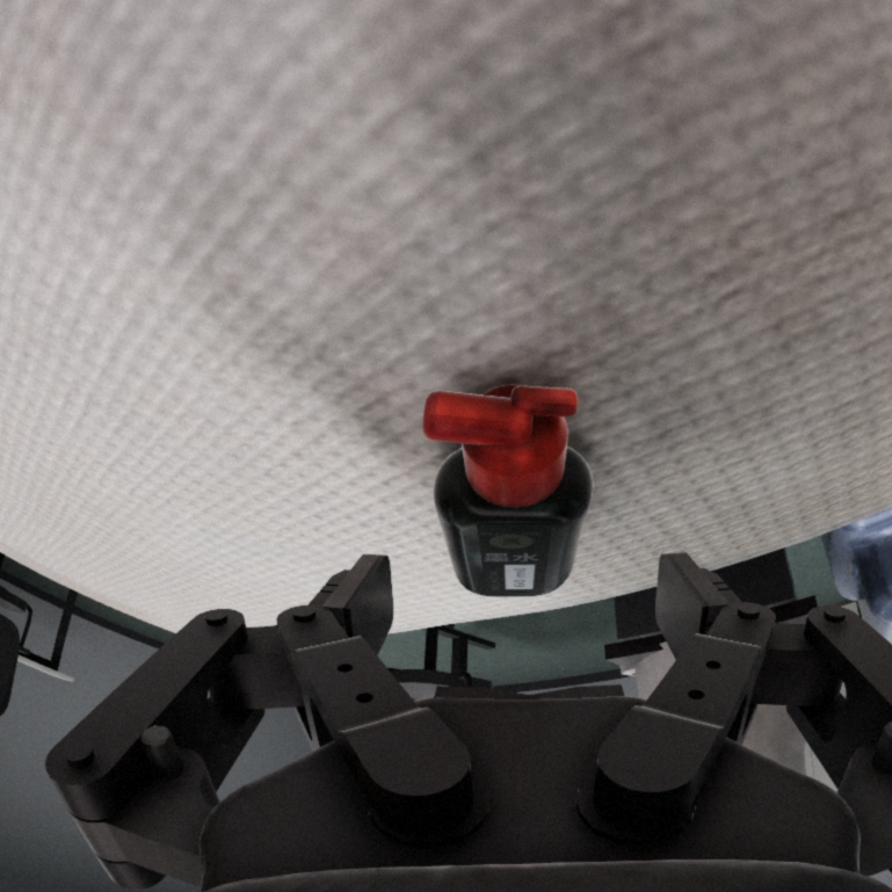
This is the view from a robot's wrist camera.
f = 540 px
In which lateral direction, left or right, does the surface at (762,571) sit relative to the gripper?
Right

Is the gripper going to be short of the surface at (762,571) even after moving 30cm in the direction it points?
No

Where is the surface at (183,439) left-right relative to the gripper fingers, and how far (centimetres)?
Left by 12.6cm

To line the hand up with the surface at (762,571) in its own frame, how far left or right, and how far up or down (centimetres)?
Right by 17.9cm; down by 8.9cm

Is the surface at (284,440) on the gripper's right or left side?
Left

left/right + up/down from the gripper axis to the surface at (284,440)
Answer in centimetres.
Left by 8.2cm; up by 3.7cm

